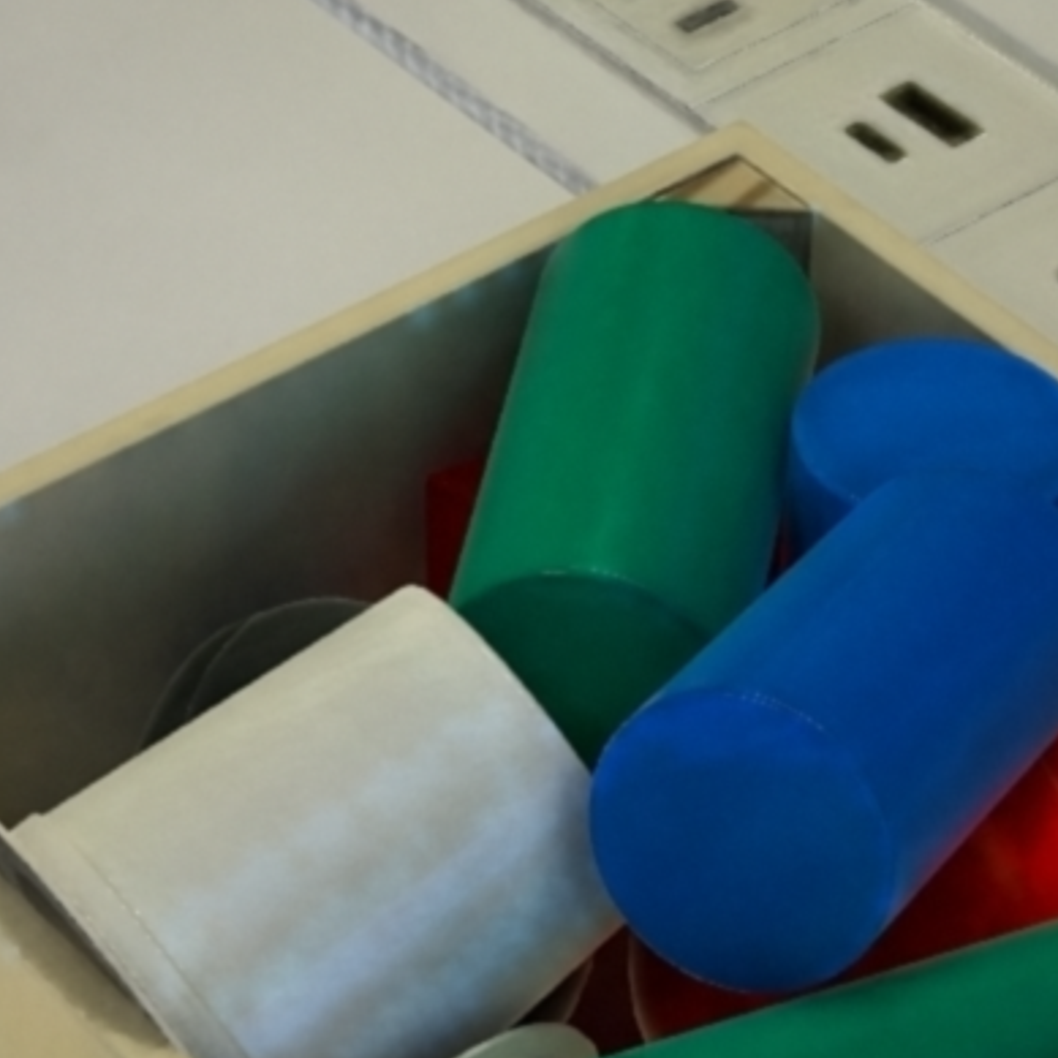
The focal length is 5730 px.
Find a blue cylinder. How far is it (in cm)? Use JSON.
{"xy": [822, 732], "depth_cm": 49.4}
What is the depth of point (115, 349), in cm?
67.4
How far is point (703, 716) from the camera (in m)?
0.498
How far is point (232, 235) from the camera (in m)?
0.691
